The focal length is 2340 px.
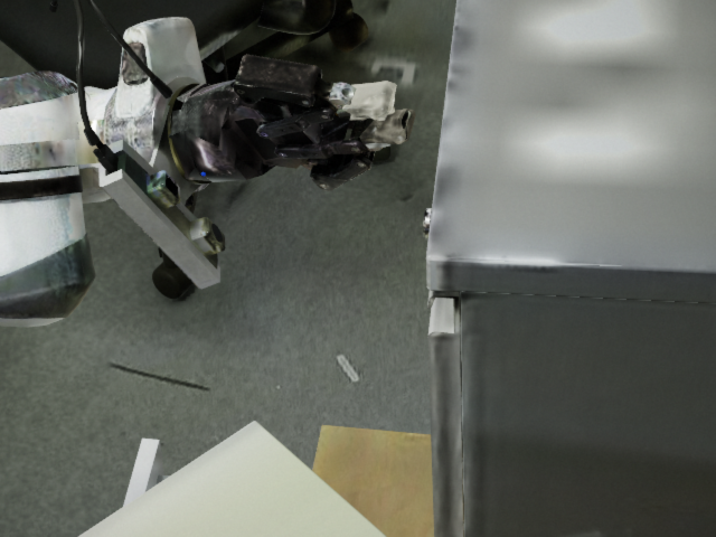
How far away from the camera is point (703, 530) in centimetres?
159.8

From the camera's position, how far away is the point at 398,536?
2.15m

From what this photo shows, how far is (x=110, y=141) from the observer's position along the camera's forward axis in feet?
5.66

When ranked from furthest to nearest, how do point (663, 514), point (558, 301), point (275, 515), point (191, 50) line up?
point (191, 50) > point (663, 514) > point (558, 301) > point (275, 515)

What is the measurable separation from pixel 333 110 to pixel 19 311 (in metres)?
0.27

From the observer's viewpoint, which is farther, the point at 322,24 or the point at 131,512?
the point at 322,24

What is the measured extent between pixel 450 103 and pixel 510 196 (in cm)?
9.6

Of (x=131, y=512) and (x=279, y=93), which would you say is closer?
(x=131, y=512)

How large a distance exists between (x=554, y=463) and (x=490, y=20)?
303 millimetres

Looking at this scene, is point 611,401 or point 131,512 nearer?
point 131,512

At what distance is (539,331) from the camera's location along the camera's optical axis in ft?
4.83

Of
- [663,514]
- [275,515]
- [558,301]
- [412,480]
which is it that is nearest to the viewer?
[275,515]

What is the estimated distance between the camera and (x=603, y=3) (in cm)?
160.1

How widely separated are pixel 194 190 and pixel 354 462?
1.803 feet

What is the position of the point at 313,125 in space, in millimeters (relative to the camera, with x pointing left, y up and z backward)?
(32, 103, -1686)

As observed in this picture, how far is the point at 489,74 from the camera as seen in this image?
155.4 centimetres

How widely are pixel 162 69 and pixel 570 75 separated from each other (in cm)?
33.1

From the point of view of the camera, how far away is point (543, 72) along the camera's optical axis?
1.55 metres

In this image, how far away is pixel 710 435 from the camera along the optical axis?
1527mm

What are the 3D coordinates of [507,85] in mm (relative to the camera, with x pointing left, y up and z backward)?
(-99, 121, -1545)

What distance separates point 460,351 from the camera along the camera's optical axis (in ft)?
4.92

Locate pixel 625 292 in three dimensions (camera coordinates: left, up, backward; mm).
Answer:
(-165, -15, -1440)

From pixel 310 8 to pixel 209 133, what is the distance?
171.3 centimetres
